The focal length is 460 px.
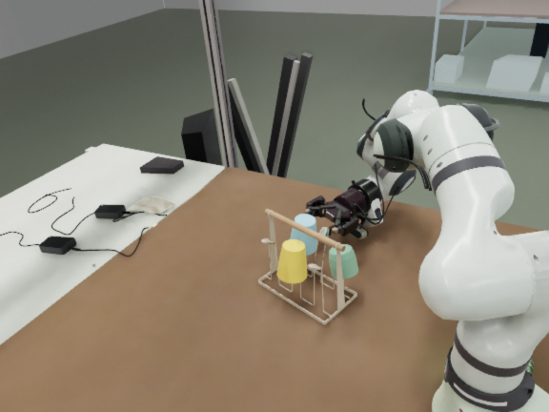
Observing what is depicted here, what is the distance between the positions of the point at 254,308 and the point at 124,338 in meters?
0.309

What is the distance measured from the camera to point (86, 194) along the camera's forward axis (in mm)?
1682

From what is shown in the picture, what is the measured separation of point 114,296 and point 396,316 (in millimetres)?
711

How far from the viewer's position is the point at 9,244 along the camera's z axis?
4.766ft

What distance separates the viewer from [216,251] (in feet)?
4.357

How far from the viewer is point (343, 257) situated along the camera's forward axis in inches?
41.77

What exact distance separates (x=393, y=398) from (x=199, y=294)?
53.4 centimetres

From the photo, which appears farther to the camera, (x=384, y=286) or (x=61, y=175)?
(x=61, y=175)

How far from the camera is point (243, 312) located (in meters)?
1.119

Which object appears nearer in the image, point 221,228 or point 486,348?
point 486,348

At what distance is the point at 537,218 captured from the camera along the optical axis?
252.7 centimetres

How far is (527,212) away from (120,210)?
2.211 meters

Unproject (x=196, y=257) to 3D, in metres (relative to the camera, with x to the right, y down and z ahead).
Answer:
(-0.219, 0.147, 1.310)

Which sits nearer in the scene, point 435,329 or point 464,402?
point 464,402

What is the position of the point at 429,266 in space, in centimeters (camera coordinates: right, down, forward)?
(21.2, 8.3, 62.5)

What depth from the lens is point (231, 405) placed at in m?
0.912

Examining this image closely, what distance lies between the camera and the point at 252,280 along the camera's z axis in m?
1.211
